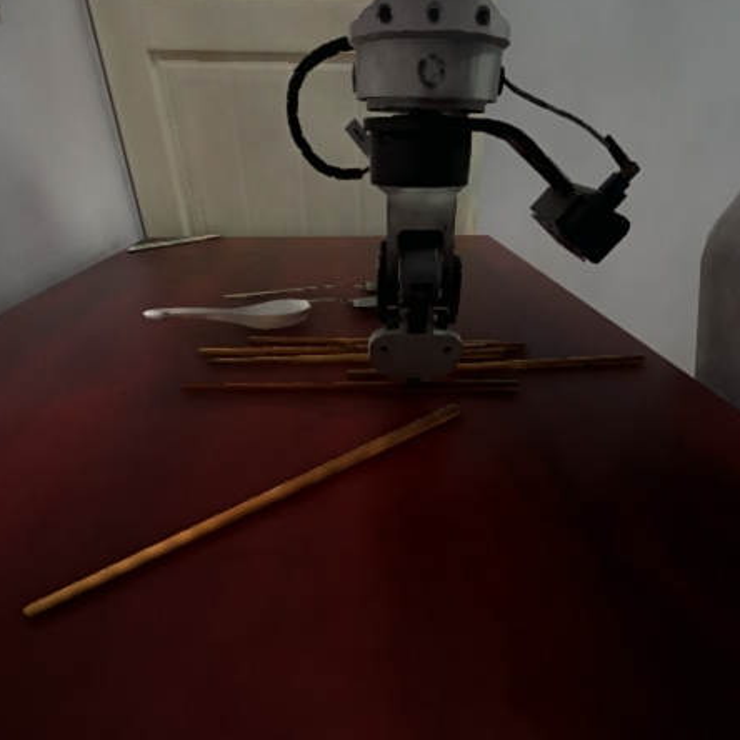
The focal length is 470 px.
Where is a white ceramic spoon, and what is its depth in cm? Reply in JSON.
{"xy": [280, 319], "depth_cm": 43.2}
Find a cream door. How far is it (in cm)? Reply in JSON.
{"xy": [127, 42], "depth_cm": 71.5}
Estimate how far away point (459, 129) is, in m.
0.237
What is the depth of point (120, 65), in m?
0.729
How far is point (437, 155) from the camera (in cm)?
24.2
